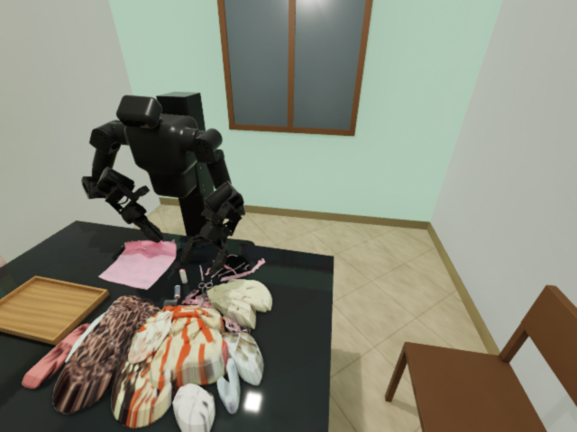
the wooden tray wall at (64, 283) distance to camera (meters) = 1.063
estimated depth of the cream cloth at (244, 301) (meters) = 0.994
the spot at (260, 117) depth (from camera) (meters) = 2.458
measured distance the white cloth at (187, 410) to the cream cloth at (244, 301) (meters) = 0.367
the wooden tray wall at (64, 283) distance from the leopard print fabric at (98, 346) (meters) = 0.413
